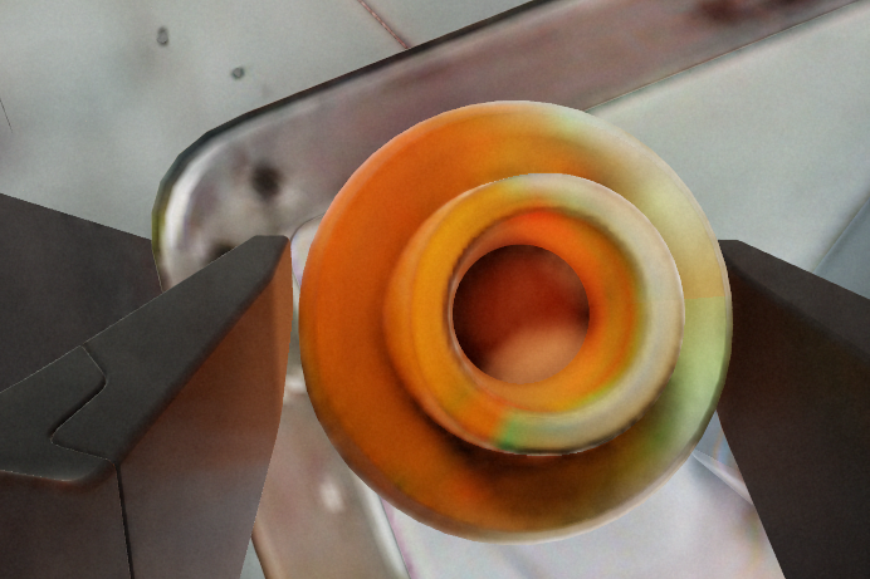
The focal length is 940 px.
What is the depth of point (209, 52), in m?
0.88
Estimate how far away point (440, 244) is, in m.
0.07
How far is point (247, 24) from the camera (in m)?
0.88
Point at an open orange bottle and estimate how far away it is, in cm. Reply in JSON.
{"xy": [534, 329], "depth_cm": 8.4}
